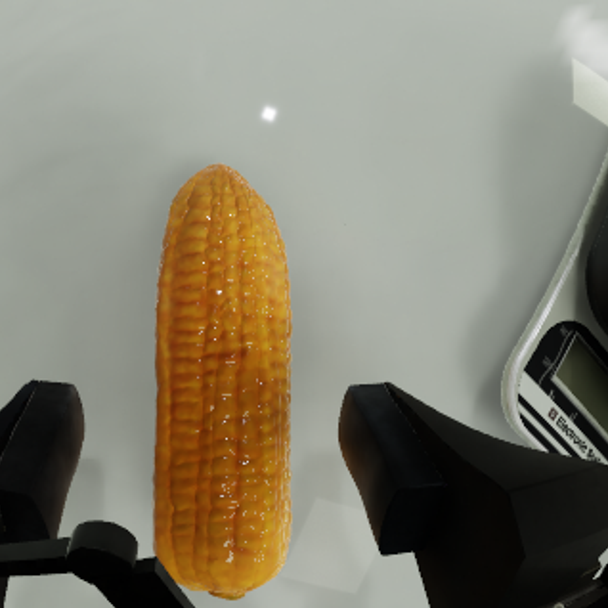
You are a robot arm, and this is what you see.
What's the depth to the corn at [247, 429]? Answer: 11.4 cm
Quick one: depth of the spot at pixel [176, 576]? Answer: 11.1 cm
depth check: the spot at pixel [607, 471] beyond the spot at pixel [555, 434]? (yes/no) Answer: no
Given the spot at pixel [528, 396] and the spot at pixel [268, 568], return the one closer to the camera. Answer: the spot at pixel [268, 568]
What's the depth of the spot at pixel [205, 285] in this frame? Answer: 11.9 cm
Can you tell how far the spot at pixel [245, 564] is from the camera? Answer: 10.9 cm
